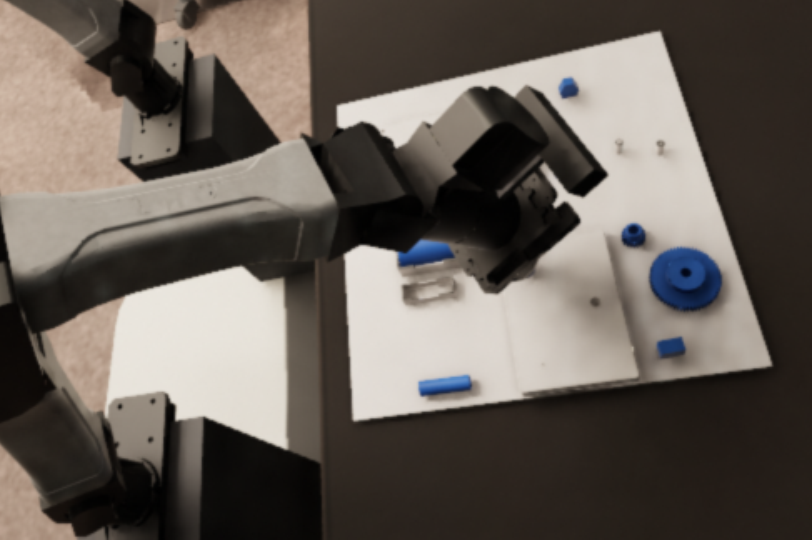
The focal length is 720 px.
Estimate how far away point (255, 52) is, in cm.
205.9
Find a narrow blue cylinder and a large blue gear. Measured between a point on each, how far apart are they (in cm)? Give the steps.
Narrow blue cylinder: pixel (461, 384), depth ≈ 68.0 cm
Large blue gear: pixel (706, 280), depth ≈ 66.4 cm
Gap in the image plane ≈ 24.5 cm
Depth gap = 68.0 - 66.4 = 1.6 cm
Straight-line distance = √(gap in the image plane² + depth gap²) = √(24.5² + 1.6²) = 24.6 cm
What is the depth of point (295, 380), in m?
1.258
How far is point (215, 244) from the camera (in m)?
0.419
